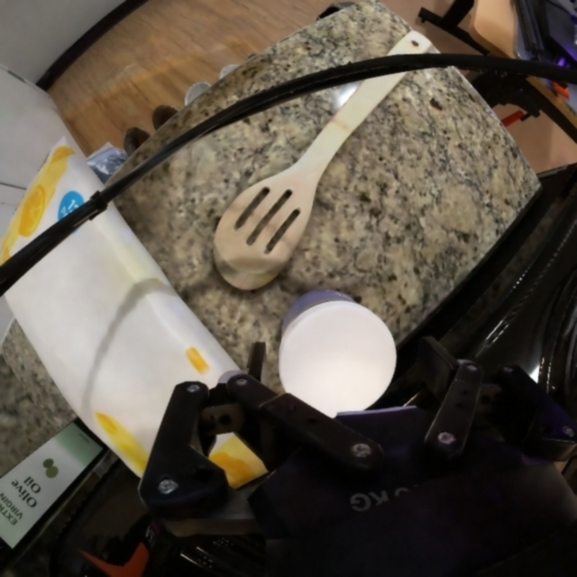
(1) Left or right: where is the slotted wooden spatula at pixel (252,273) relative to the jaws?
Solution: left
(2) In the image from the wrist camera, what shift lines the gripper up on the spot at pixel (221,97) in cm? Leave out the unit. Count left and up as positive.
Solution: (+8.9, +18.2)
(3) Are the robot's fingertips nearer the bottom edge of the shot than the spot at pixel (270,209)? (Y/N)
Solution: Y
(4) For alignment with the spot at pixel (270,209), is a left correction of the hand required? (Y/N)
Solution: Y
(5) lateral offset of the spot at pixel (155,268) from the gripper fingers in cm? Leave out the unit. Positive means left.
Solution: +13.1
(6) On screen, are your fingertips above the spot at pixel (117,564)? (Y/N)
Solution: Y
